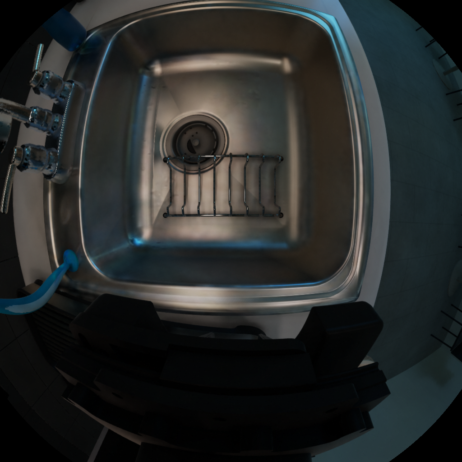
up or down, gripper frame, gripper line to the wire plate stand at (164, 160), how far
Measure in cm. Digits only. Use signs: + is down.
-14.7
How far does the arm still need to advance before the fingertips are even with the wire plate stand at (164, 160) in cm? Digits only.
22.2
Robot, how far are your fingertips from point (61, 314) in cm? Digits only.
26.6
